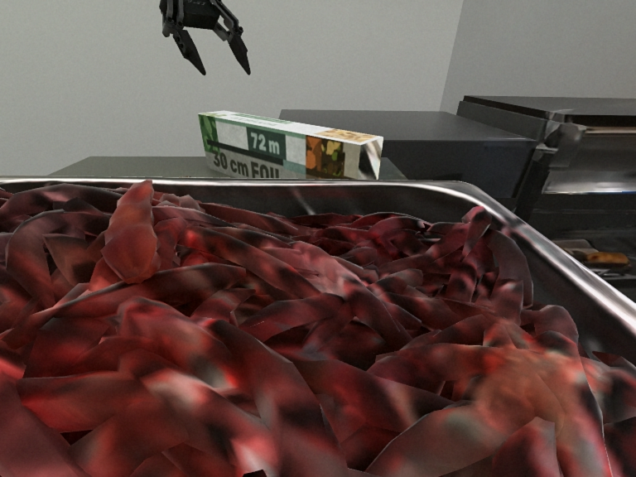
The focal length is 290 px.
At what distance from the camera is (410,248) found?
0.412 feet

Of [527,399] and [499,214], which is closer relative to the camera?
[527,399]

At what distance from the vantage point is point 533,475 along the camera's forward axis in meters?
0.04

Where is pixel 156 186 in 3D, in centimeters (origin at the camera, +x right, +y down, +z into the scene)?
(-10.1, -3.2, 17.8)

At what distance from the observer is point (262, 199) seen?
0.18m

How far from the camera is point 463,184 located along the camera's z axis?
0.618 ft

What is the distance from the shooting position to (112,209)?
9.8 cm

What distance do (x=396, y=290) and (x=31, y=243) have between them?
0.356 feet

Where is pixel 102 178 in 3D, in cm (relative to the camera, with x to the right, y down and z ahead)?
(-13.9, -3.9, 18.5)

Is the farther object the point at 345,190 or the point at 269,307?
the point at 345,190

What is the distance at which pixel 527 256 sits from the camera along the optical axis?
4.82 inches

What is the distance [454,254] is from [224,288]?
9.1 cm

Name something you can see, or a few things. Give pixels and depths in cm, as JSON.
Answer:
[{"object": "chili pod", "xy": [493, 382], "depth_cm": 5.9}, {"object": "dried red chili", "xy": [139, 241], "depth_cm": 6.4}]

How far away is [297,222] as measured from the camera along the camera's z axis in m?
0.18

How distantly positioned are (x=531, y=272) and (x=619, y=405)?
0.06m

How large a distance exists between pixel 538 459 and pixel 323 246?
0.364 feet

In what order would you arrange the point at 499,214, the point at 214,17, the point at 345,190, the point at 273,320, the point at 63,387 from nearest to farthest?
1. the point at 63,387
2. the point at 273,320
3. the point at 499,214
4. the point at 345,190
5. the point at 214,17

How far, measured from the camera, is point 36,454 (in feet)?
0.12
